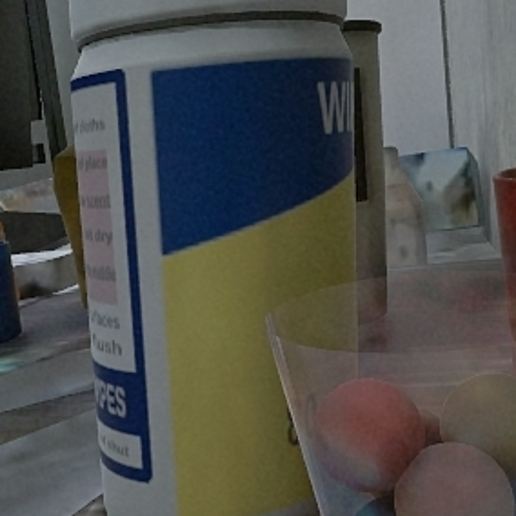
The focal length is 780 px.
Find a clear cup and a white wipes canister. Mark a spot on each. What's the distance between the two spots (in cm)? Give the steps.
Clear cup: at (476, 360), depth ≈ 17.6 cm
White wipes canister: at (206, 435), depth ≈ 26.5 cm
Gap in the image plane ≈ 7.7 cm
Depth gap = 26.5 - 17.6 = 8.9 cm
Straight-line distance = √(gap in the image plane² + depth gap²) = √(7.7² + 8.9²) = 11.8 cm
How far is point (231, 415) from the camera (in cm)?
26.5
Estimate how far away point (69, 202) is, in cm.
66.2
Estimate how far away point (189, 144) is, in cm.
25.3
